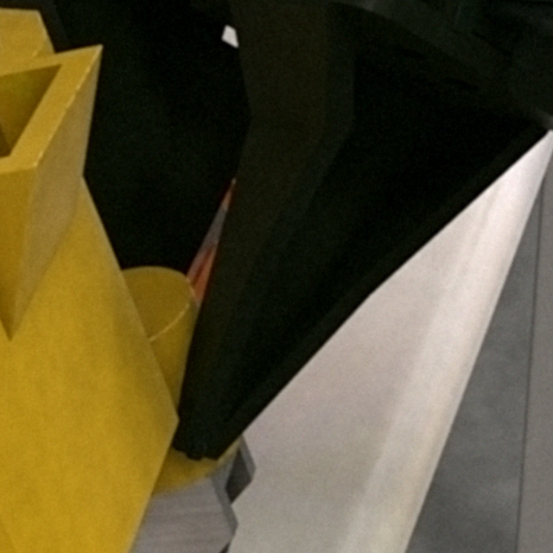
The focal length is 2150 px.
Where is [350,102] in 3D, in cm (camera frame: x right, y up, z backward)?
(1.2, 2.7, -34.1)

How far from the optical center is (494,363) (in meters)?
1.625

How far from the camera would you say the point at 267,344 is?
1.202 feet

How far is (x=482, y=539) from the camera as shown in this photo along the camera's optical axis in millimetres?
1485

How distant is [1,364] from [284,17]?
0.254 ft

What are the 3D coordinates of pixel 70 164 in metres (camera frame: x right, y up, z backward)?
(-0.029, 0.016, -0.306)

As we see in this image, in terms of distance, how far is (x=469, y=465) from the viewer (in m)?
1.541

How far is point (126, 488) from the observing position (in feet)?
1.068

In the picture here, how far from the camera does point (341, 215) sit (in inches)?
14.54

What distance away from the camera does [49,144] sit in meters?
0.285

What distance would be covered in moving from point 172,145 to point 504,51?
0.074m

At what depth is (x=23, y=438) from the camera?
0.971ft

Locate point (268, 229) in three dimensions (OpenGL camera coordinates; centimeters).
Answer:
(-0.1, 0.8, -34.8)

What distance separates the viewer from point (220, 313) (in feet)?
1.161
